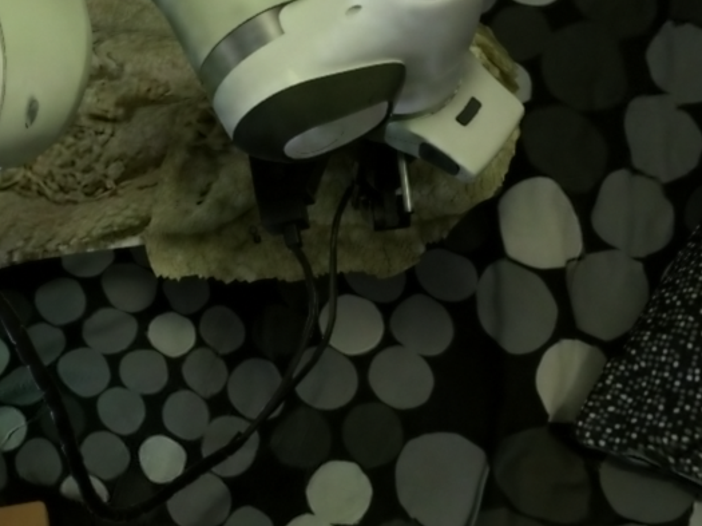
Of the spot at (67,340) and the spot at (444,26), the one farther from the camera is the spot at (67,340).
The vector from the spot at (214,138) to the spot at (444,26) has a length of 0.34 metres.
The distance between the lens and the spot at (214,138) is 1.33 metres.
